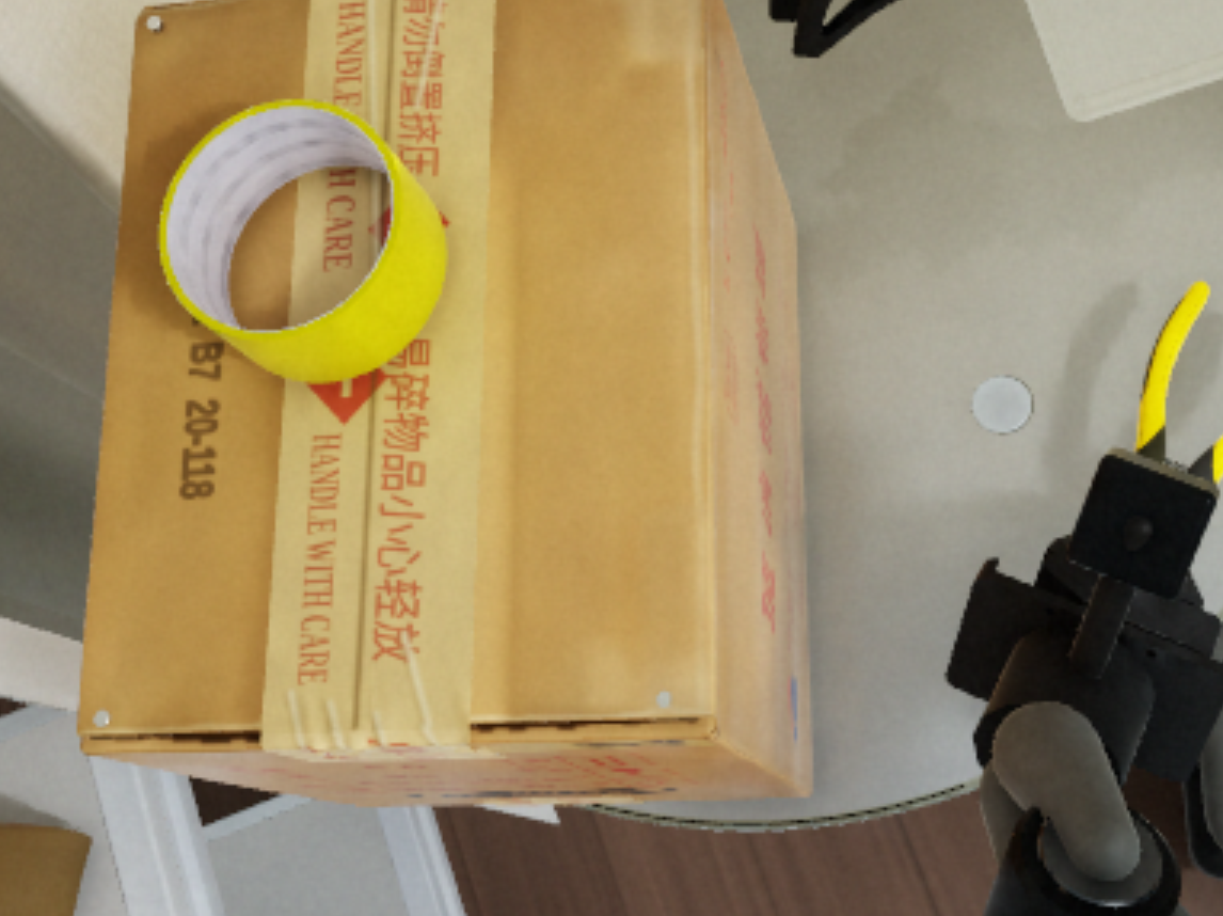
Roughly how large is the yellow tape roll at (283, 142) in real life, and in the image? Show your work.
Real span ≈ 9.5 cm
Edge pixels: (201, 140), (406, 345)
Apparent span = √((406 - 201)² + (345 - 140)²) = 290 px
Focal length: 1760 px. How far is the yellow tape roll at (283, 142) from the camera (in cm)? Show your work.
Distance from the camera = focal length · real span / apparent span = 1760 · 9.5 / 290 = 57.7 cm
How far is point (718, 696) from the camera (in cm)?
56.4
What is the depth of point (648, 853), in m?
1.542
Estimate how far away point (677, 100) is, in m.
0.608
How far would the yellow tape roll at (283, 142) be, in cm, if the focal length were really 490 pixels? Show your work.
Distance from the camera = focal length · real span / apparent span = 490 · 9.5 / 290 = 16.1 cm
